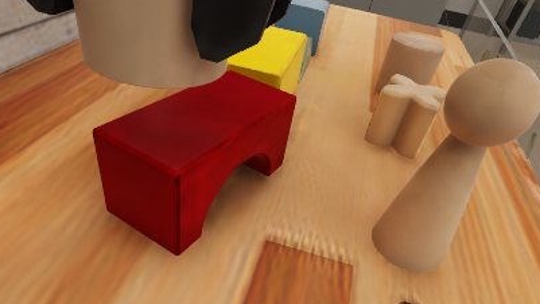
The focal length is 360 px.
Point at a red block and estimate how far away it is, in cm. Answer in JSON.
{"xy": [156, 145], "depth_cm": 9.2}
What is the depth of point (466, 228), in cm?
13.2
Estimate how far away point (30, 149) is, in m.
0.13
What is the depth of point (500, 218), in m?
0.14
